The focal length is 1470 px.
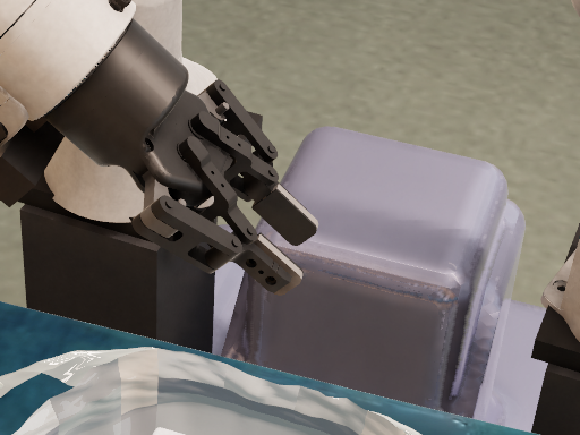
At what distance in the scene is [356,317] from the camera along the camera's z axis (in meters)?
1.317

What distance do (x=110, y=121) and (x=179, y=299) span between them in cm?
64.1

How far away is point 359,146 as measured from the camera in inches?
55.58

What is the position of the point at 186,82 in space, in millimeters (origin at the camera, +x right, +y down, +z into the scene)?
(-58, -75, 816)

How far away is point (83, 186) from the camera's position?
1316 millimetres

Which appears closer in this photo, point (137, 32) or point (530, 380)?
point (137, 32)

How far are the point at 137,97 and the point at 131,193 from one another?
527mm

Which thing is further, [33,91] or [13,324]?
[13,324]

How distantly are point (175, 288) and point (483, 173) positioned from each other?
0.313 meters

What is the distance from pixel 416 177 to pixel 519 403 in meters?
0.429

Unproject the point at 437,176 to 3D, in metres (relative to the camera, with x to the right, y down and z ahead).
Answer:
(0.139, -0.039, 1.382)

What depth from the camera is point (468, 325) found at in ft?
4.309

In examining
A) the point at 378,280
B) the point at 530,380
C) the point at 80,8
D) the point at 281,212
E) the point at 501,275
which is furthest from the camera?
the point at 530,380

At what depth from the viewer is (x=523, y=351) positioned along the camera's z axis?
1762 mm

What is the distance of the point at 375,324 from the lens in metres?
1.314

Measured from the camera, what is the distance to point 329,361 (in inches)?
53.53

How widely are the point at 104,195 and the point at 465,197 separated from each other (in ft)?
1.087

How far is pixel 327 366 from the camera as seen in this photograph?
4.474 feet

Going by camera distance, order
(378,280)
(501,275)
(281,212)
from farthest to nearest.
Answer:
(501,275) → (378,280) → (281,212)

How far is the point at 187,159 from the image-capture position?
820mm

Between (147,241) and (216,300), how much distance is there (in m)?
0.460

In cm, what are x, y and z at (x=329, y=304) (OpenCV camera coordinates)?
(3.5, 7.8, 131.7)

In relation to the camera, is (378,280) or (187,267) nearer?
(378,280)
